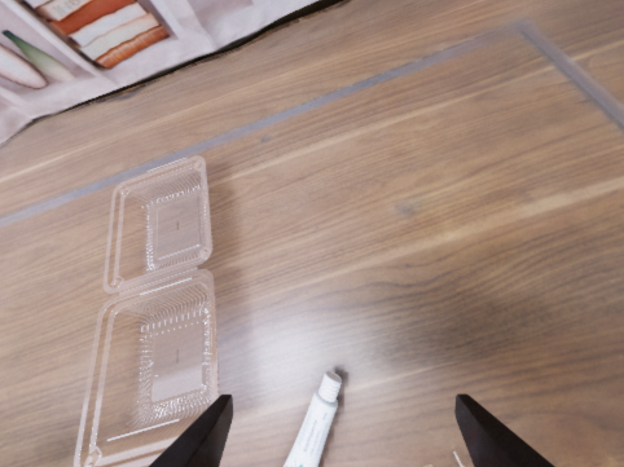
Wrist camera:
For the fingers to line up with the clear clamshell container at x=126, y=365, the hand should shift 22.7 cm left.
From the current fingertip position, the surface at x=347, y=215 is reached by moving 1.8 cm right, 4.0 cm up and 21.2 cm forward.
To land the fingertips on the surface at x=593, y=246, translate the gripper 25.8 cm right, 1.9 cm up and 14.9 cm forward.
